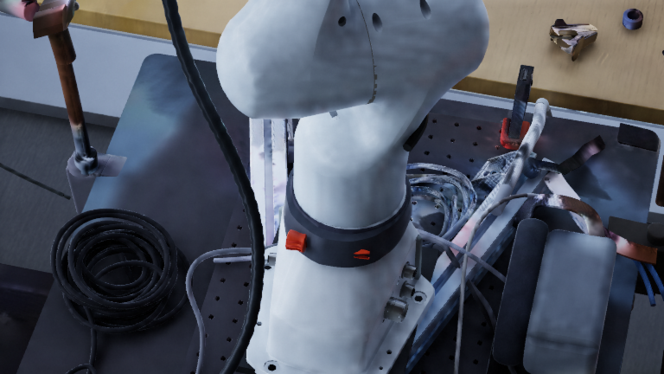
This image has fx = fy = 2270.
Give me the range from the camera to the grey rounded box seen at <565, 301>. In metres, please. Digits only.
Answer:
2.30
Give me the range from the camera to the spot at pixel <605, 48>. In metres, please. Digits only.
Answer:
2.67
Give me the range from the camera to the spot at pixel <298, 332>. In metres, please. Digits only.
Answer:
2.23
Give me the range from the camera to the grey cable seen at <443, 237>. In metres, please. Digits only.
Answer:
2.40
